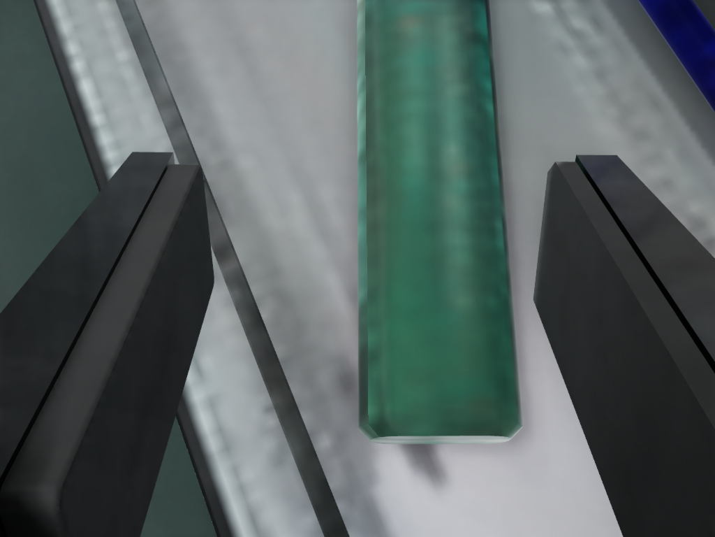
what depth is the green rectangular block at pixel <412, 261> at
Approx. 96 mm
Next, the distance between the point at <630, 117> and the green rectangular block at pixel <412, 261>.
Approx. 47 mm
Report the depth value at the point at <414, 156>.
Approx. 102 mm
